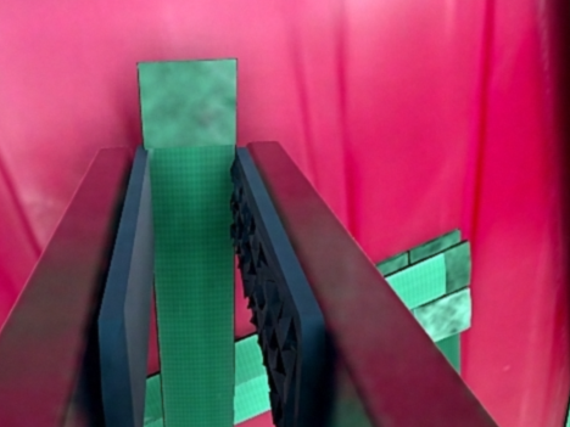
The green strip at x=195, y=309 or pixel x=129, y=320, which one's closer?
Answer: pixel x=129, y=320
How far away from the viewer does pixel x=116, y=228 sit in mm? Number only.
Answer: 63
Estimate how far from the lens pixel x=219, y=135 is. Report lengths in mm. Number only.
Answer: 87
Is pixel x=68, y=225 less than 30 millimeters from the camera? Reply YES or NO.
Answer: NO.
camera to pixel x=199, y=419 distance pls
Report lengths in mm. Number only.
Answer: 116
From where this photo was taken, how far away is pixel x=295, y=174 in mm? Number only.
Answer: 77
